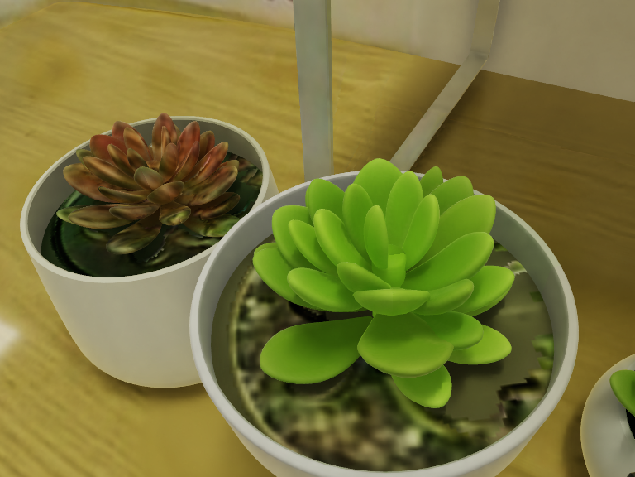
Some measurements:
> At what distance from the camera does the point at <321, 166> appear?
204 mm
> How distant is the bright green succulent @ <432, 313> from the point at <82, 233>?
149 mm
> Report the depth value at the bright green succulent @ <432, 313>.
109 mm
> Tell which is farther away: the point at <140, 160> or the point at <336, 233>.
the point at <140, 160>
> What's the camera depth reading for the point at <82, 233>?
205 mm
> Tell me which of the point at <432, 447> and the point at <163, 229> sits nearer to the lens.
the point at <432, 447>
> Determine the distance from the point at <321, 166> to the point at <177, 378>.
95 mm
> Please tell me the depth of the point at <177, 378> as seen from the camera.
199 mm
